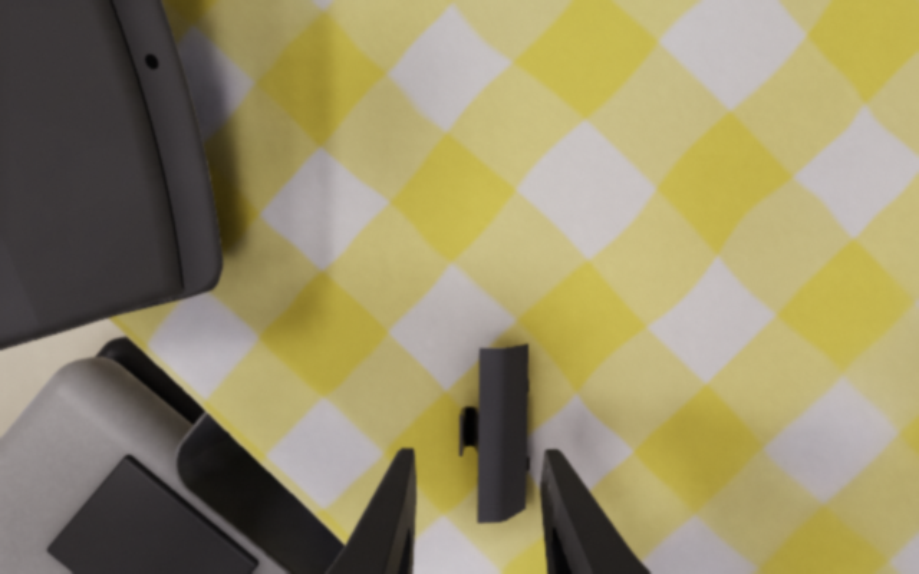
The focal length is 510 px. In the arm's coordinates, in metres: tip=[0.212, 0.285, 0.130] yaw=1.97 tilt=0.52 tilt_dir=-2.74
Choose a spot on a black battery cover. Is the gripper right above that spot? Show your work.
Black battery cover: pixel (496, 392)
Going straight down, the gripper lands at: (473, 397)
Offset right in the image ≈ 0.007 m
Offset up in the image ≈ 0.006 m
Image right, in the arm's axes = (cos(yaw), sin(yaw)) = (cos(1.97), sin(1.97)) = (-0.389, 0.921)
Image up, in the arm's axes = (-sin(yaw), cos(yaw)) = (-0.921, -0.389)
Move = offset right · image right + offset up · image up = 0.007 · (-0.389, 0.921) + 0.006 · (-0.921, -0.389) = (-0.008, 0.004) m
New position = tip + move = (0.212, 0.285) + (-0.008, 0.004) = (0.204, 0.289) m
Length of the move = √((-0.008)² + 0.004²) = 0.009 m
Lined up (within 0.02 m)? 0.009 < 0.02, so yes
